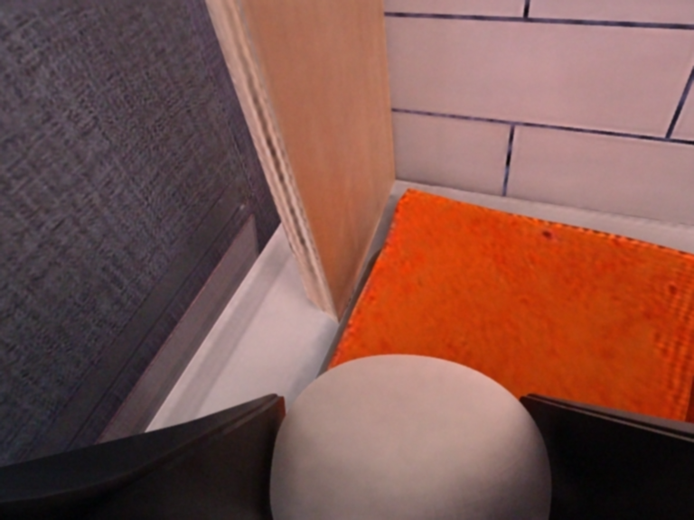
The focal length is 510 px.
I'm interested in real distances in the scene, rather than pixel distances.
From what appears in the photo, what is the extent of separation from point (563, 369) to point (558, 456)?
7.4cm

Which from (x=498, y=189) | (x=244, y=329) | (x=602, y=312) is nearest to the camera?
(x=602, y=312)

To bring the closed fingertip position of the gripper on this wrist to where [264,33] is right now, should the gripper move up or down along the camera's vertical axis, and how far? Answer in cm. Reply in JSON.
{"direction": "up", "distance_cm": 7.7}

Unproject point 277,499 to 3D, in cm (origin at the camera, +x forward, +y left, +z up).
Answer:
(7.5, 1.0, -3.5)

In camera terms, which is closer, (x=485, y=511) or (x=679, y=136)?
(x=485, y=511)

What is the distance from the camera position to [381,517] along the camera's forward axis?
64 millimetres

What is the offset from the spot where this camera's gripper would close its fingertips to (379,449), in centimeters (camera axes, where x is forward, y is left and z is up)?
(-2.8, 0.5, 0.4)

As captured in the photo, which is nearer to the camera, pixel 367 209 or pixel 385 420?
pixel 385 420

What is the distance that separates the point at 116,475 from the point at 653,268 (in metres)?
0.172

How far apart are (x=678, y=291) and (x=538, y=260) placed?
1.62 inches

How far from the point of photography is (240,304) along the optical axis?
0.195 metres

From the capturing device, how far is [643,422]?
0.059m

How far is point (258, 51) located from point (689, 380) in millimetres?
138

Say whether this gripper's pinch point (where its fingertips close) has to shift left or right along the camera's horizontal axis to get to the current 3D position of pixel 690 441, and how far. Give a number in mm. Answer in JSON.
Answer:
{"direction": "right", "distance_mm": 24}

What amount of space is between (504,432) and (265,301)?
133mm

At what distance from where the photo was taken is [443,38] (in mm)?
171

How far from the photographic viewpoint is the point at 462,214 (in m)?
0.193

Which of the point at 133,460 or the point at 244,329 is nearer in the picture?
the point at 133,460

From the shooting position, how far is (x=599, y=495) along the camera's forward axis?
67 millimetres

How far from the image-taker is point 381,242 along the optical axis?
0.206m

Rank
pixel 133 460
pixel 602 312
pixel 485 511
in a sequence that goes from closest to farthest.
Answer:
1. pixel 133 460
2. pixel 485 511
3. pixel 602 312

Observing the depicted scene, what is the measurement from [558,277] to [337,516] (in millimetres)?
125

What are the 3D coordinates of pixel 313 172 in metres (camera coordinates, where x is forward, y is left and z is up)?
(0.142, 0.009, 0.024)

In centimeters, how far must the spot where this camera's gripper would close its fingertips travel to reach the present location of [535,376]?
6.5

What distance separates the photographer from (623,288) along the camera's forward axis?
160mm

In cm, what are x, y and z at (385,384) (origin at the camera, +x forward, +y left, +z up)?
(8.1, -0.6, -2.0)

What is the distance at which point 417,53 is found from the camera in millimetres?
179
